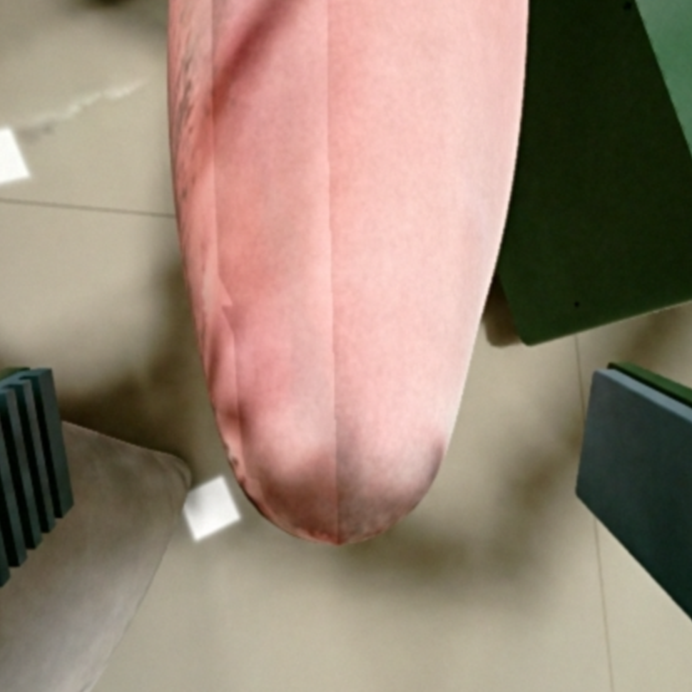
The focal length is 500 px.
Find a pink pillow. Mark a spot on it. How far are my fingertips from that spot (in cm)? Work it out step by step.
Where the fingertips would meet: pixel (323, 437), depth ≈ 8.2 cm
Pink pillow: pixel (301, 149), depth ≈ 8.3 cm
Forward = object depth − fingertip depth = 8.3 − 8.2 = 0.1 cm
Right of the fingertips ≈ -0.4 cm
Down from the fingertips ≈ -4.7 cm
Straight-line distance = √(forward² + right² + down²) = √(0.1² + (-0.4)² + (-4.7)²) = 4.7 cm
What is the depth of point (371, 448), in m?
0.076
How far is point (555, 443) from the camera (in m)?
0.520
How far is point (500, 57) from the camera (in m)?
0.111
